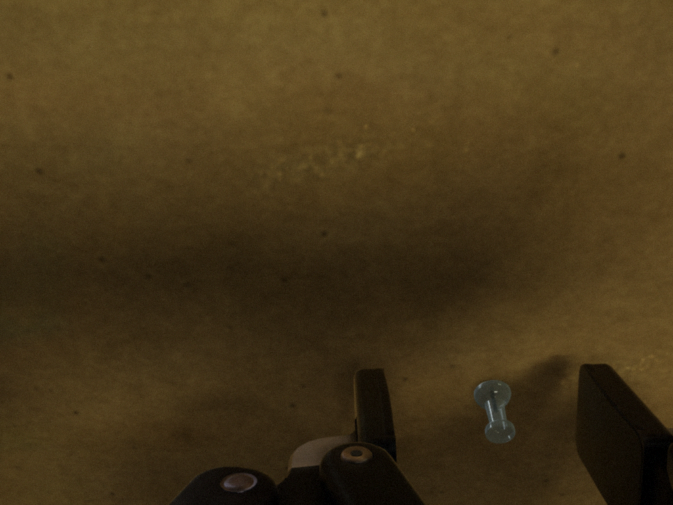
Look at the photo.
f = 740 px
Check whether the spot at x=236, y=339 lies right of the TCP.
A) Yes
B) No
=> B
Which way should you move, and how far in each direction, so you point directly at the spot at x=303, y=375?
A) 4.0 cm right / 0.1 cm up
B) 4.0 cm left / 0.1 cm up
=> B
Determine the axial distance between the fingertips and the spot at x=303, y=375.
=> 1.4 cm
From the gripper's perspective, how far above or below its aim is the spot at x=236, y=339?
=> 1.3 cm up
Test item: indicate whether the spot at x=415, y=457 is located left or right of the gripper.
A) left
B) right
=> A
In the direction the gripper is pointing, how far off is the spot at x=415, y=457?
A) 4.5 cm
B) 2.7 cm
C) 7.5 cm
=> B
